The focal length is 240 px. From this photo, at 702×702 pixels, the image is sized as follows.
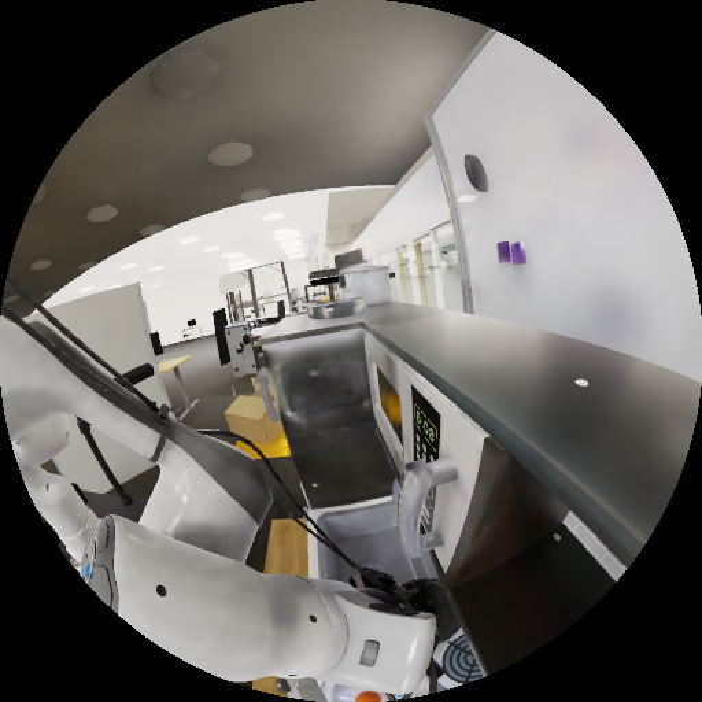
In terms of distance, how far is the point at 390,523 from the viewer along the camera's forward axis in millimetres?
421

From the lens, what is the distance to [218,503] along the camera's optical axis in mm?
131

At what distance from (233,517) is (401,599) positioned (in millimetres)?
167

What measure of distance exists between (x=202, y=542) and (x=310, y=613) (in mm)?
87

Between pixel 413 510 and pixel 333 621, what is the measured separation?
9.0 cm

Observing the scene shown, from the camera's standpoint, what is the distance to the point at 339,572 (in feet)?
1.077

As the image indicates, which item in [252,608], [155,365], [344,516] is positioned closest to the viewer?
[252,608]

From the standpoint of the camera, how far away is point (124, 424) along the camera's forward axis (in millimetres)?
103

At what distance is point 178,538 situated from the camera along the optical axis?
0.100m

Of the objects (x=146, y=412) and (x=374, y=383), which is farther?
(x=374, y=383)

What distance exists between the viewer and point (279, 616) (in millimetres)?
64

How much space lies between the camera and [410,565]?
12.70 inches

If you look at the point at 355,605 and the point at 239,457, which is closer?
the point at 355,605

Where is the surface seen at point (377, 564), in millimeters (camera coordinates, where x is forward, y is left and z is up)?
(338, -51, -410)

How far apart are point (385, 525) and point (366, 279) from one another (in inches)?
21.11

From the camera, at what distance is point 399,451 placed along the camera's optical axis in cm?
24.8

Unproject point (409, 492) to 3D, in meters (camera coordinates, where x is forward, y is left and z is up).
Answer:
(0.107, -0.030, -0.073)
